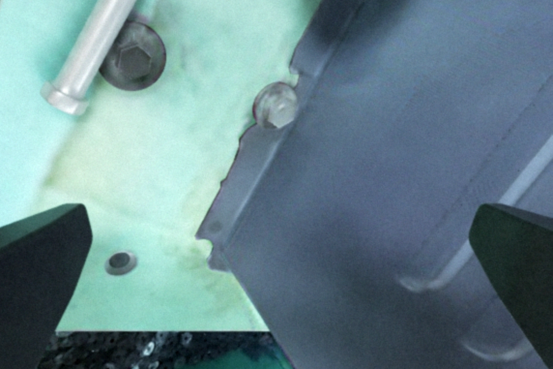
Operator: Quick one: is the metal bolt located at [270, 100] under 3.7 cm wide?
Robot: yes
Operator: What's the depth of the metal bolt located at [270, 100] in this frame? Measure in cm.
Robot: The camera is 21 cm from the metal bolt located at [270, 100].
